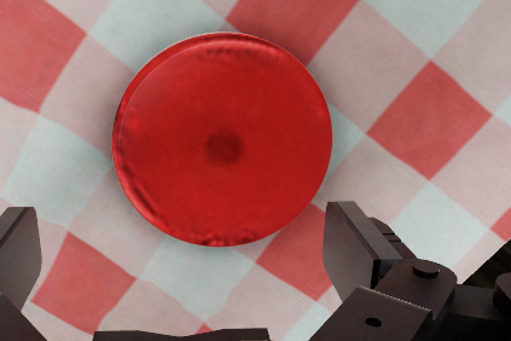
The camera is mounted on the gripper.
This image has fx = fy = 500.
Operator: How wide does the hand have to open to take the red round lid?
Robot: around 0.096 m
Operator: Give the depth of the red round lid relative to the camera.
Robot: around 0.218 m
